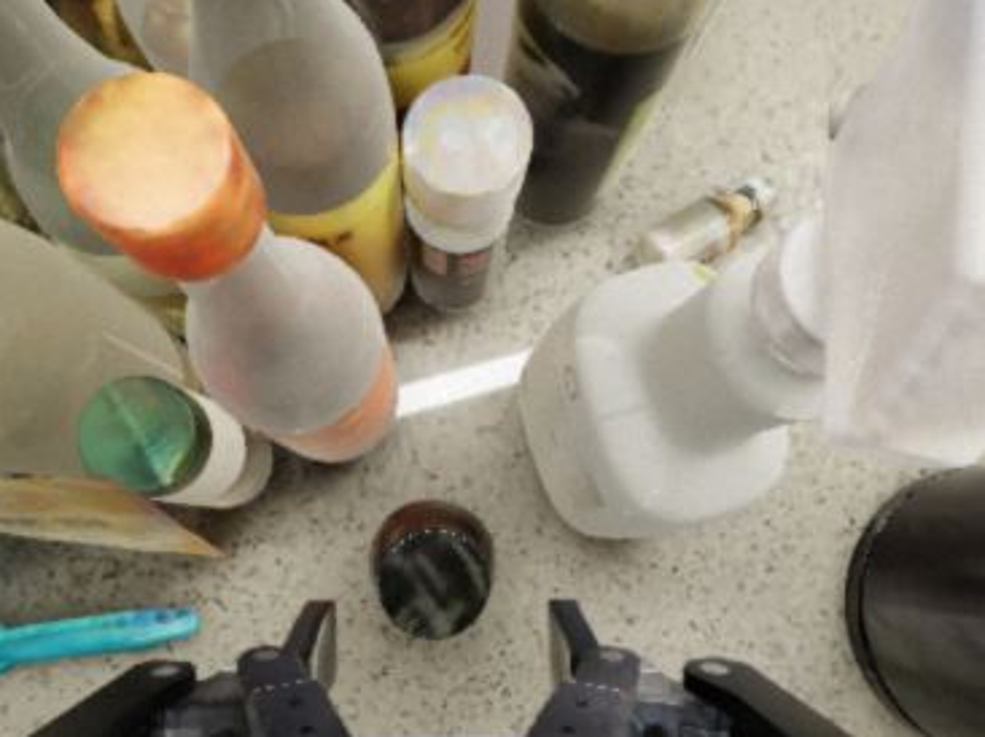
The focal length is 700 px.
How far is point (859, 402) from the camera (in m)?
0.117
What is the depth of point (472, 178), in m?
0.241
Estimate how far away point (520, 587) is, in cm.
35.7
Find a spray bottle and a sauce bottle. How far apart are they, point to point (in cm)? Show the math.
Spray bottle: at (676, 434), depth ≈ 20.9 cm
Sauce bottle: at (316, 321), depth ≈ 19.9 cm
Offset in the image plane ≈ 11.1 cm
Depth offset = 20.9 − 19.9 = 1.0 cm
Distance = √(offset in the image plane² + depth offset²) = √(11.1² + 1.0²) = 11.1 cm
